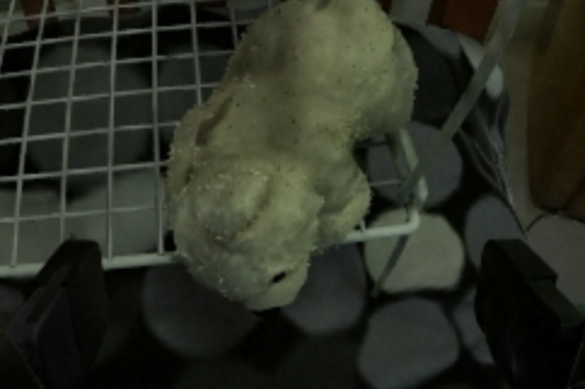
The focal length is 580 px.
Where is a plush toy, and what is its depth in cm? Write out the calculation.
Pixel: (349, 59)
Endpoints: (215, 89), (369, 198)
Apparent span = sqrt((369 - 215)^2 + (198 - 89)^2) = 189 px
True span ≈ 9.2 cm
Depth = focal length * true span / apparent span = 580 * 9.2 / 189 = 28.2 cm
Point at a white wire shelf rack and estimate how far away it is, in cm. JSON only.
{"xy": [109, 158], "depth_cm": 32.0}
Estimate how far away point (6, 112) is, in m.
0.472
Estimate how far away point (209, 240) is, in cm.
22.9
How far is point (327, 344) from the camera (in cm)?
40.9
